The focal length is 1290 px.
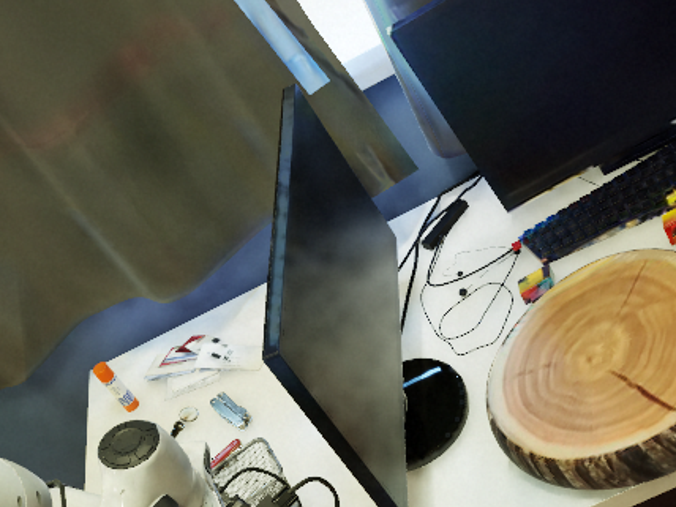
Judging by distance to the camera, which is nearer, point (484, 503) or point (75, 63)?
point (484, 503)

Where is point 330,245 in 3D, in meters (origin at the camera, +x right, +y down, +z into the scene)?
(-0.009, -0.010, 1.696)

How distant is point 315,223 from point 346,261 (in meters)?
0.089

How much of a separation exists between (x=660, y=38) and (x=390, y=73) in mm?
421

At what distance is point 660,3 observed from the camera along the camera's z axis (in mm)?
1886

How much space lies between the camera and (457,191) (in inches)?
86.50

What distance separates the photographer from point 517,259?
6.558 feet

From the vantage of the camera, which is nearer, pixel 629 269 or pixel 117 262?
pixel 629 269

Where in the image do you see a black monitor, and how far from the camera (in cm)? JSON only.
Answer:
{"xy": [324, 272], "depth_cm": 163.3}

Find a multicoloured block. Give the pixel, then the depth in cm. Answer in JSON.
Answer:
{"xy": [531, 278], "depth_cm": 191.0}

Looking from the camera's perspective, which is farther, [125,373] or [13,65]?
[125,373]

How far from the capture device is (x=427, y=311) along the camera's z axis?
2.011m

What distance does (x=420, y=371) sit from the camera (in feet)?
6.210

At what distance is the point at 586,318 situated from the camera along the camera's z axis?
1.735 m

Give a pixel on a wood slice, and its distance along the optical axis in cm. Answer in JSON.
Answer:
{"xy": [623, 330], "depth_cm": 168.2}

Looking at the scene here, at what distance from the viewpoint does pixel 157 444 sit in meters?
1.373

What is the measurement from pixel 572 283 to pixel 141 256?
69.6 centimetres

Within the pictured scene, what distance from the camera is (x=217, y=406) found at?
205.7 centimetres

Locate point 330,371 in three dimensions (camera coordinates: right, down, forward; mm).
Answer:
(-8, 140, 1520)

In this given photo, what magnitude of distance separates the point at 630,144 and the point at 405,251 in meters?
0.407
